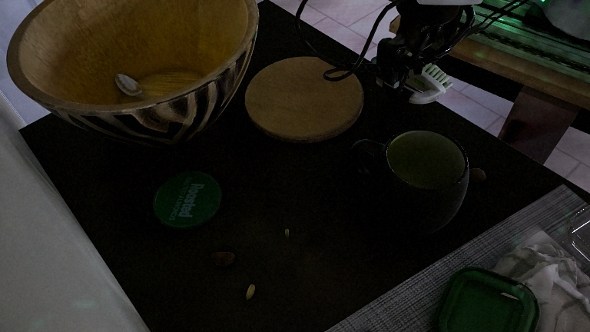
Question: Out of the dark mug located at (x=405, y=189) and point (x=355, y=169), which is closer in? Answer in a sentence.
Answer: The dark mug located at (x=405, y=189) is nearer the lens.

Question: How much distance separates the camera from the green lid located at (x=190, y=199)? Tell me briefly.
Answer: 566 millimetres from the camera.

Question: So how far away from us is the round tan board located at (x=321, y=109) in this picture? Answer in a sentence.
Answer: The round tan board located at (x=321, y=109) sits about 649 millimetres away.

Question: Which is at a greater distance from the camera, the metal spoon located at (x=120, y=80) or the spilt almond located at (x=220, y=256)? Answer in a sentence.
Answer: The metal spoon is farther.

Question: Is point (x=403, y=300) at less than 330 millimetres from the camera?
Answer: no

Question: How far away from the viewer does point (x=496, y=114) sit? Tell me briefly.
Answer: Approximately 1642 millimetres.

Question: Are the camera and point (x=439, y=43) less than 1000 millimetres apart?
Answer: yes

